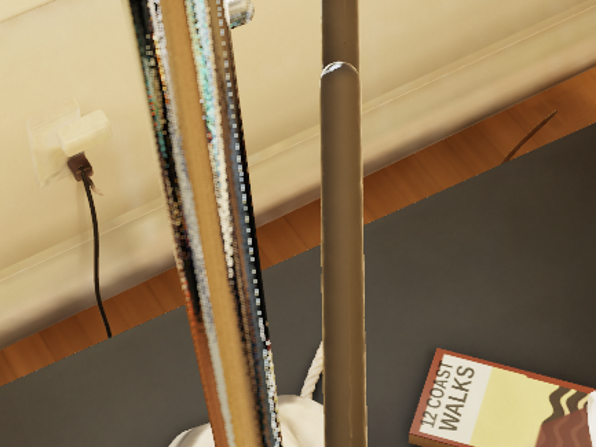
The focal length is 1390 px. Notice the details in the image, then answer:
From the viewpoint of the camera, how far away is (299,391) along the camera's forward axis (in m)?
1.385

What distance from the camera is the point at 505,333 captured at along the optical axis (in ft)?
4.641

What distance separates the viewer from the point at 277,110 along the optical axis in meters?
1.930

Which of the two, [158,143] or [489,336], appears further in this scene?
[489,336]

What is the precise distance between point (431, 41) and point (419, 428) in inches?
31.93

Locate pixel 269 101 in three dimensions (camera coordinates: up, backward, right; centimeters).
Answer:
(16.6, -190.6, -3.9)

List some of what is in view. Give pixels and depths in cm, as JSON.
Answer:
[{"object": "metal clothes rack", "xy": [183, 76], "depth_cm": 33.9}]

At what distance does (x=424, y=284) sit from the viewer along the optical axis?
4.776ft

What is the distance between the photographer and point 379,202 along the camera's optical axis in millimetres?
2094

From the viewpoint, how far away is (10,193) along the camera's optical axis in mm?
1773

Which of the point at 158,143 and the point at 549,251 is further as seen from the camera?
the point at 549,251

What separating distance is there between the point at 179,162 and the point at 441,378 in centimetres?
102.5

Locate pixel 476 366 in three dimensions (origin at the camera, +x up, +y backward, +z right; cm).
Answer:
(-14.1, -136.9, 17.7)

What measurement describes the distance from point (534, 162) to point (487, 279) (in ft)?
0.550

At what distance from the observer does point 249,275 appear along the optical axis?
0.415 m

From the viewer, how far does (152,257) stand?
78.46 inches

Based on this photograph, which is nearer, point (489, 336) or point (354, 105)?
point (354, 105)

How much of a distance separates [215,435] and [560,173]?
1096 millimetres
